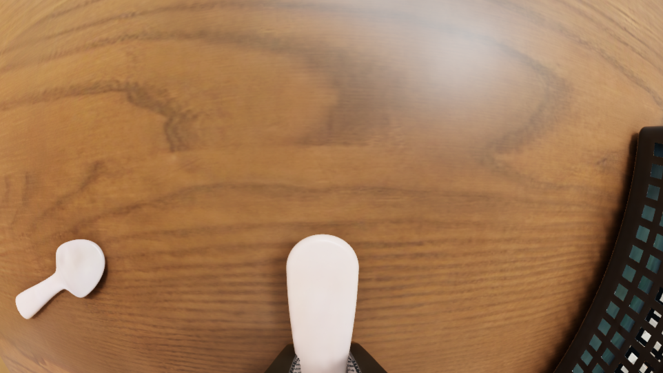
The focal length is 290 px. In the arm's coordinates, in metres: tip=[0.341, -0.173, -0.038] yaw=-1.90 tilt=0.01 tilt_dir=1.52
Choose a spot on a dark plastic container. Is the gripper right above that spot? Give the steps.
Dark plastic container: pixel (617, 336)
Spot straight below the gripper: (323, 321)
Error right in the image ≈ 0.253 m
Error up in the image ≈ -0.056 m
Image right, in the arm's axes = (cos(yaw), sin(yaw)) = (cos(-1.90), sin(-1.90)) = (-0.323, -0.946)
Image up, in the arm's axes = (-sin(yaw), cos(yaw)) = (0.946, -0.323)
Move = error right × image right + error up × image up = 0.253 × (-0.323, -0.946) + (-0.056) × (0.946, -0.323) = (-0.135, -0.221) m
Goal = tip + move = (0.341, -0.173) + (-0.135, -0.221) = (0.206, -0.394) m
Distance to move = √((-0.135)² + (-0.221)²) = 0.259 m
Lined up (within 0.02 m)? 0.259 ≥ 0.02, so no
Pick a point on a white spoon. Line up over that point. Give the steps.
White spoon: pixel (72, 268)
Spot straight below the gripper: (323, 321)
Error right in the image ≈ -0.140 m
Error up in the image ≈ 0.023 m
Image right, in the arm's axes = (cos(yaw), sin(yaw)) = (cos(-1.90), sin(-1.90)) = (-0.323, -0.946)
Image up, in the arm's axes = (-sin(yaw), cos(yaw)) = (0.946, -0.323)
Move = error right × image right + error up × image up = -0.140 × (-0.323, -0.946) + 0.023 × (0.946, -0.323) = (0.067, 0.125) m
Goal = tip + move = (0.341, -0.173) + (0.067, 0.125) = (0.408, -0.048) m
Distance to move = √(0.067² + 0.125²) = 0.142 m
Lined up to begin with (within 0.02 m)? 0.142 ≥ 0.02, so no
